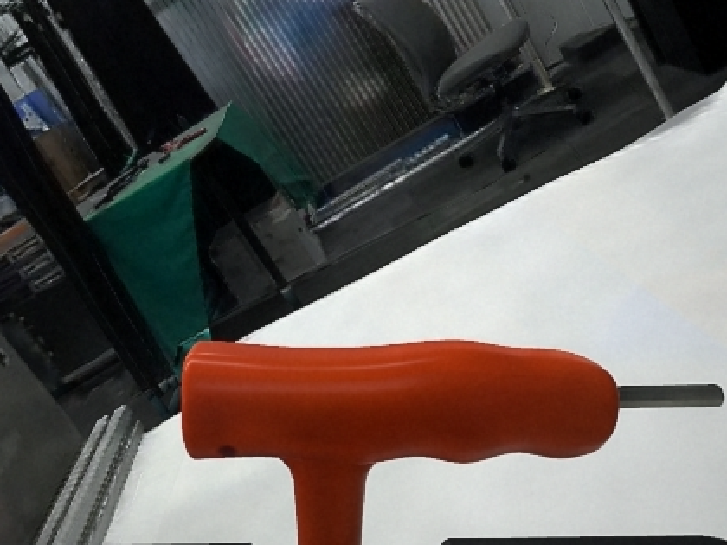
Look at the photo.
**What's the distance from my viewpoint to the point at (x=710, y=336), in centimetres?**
46.2 centimetres

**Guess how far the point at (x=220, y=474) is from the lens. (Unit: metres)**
0.646 metres

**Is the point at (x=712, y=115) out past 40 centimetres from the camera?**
yes

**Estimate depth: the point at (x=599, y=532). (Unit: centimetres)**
39.3 centimetres

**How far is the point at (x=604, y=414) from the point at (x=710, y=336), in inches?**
14.7 inches

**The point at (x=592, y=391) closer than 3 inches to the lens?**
no

